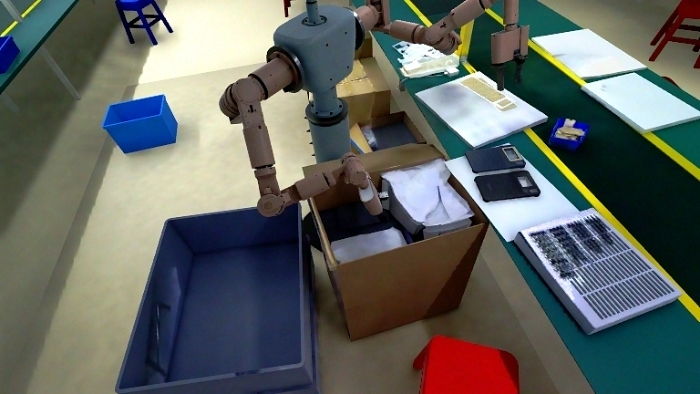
[request] Find the distance between the white wrapping paper @ <403, 194> and the brown carton @ <381, 322>.
A: 0.30 m
B: 0.61 m
[reply] B
[request] Compare the white sheet @ <534, 214> with point <411, 229>: which one is closer to the camera?
A: point <411, 229>
B: the white sheet @ <534, 214>
[reply] B
[request] How much more remote from the camera is point <364, 98> than point <222, 234>?
A: 0.12 m
B: 1.17 m
C: 0.26 m
D: 0.55 m
[reply] D
[request] How far away does the white wrapping paper @ <403, 194> sit from the point where this was shot?
A: 2.53 m
B: 1.39 m
[reply] B
